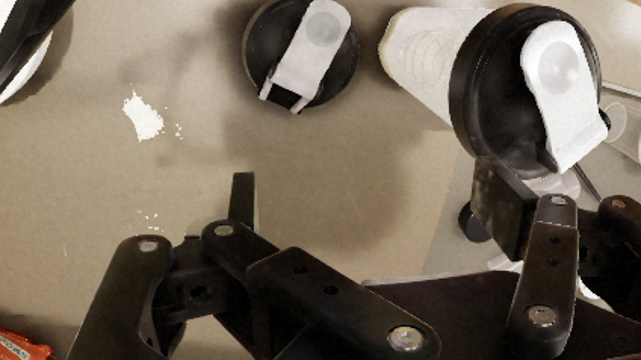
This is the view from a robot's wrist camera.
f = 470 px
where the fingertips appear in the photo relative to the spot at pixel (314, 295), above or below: above
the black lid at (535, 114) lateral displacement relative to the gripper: right by 0.09 m
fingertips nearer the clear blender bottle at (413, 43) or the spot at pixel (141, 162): the clear blender bottle
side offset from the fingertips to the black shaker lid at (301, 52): left by 0.01 m
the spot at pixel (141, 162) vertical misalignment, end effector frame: down by 0.09 m
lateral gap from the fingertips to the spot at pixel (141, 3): left by 0.14 m
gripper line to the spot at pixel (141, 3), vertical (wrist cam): up by 0.05 m
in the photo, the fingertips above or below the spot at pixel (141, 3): below
